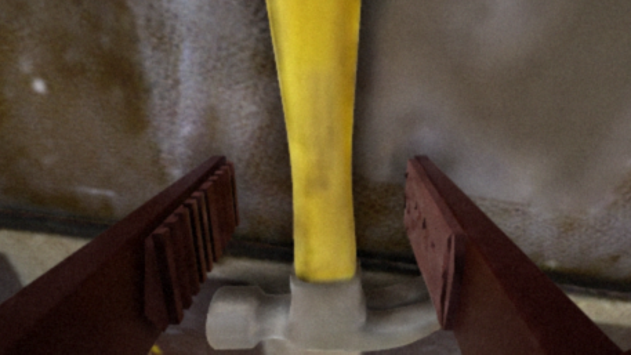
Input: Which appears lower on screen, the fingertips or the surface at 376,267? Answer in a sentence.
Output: The surface at 376,267 is lower in the picture.
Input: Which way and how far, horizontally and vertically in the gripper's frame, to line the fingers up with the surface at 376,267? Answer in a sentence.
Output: The gripper should go 20 millimetres to the right and 39 millimetres down.
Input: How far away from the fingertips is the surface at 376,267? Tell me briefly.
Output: 47 millimetres from the fingertips.
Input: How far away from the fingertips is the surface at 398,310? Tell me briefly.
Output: 56 millimetres from the fingertips.
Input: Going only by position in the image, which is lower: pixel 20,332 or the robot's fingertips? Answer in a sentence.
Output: Pixel 20,332 is lower in the image.
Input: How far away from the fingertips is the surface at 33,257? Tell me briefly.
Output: 116 millimetres from the fingertips.
